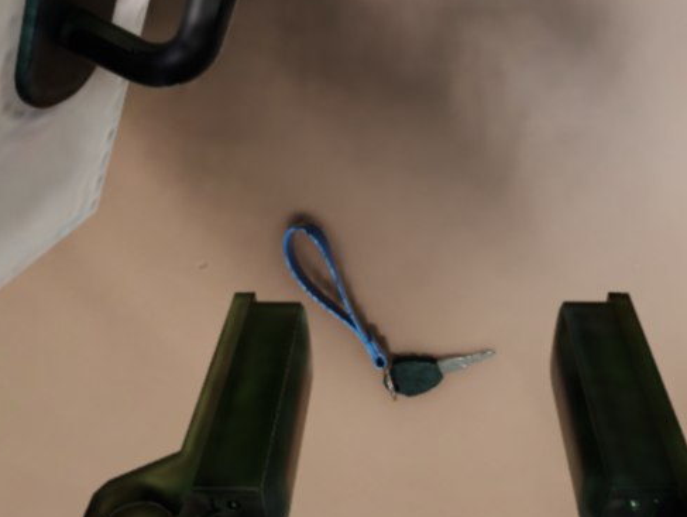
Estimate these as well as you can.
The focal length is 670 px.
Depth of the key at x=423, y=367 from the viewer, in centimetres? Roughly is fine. about 37 cm
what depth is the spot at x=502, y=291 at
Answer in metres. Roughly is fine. about 0.34 m
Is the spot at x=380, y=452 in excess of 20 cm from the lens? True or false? true
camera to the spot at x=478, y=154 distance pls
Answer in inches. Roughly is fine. about 12 in
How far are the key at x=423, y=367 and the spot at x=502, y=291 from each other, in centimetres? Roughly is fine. about 6 cm
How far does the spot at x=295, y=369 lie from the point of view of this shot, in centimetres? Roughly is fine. about 14 cm
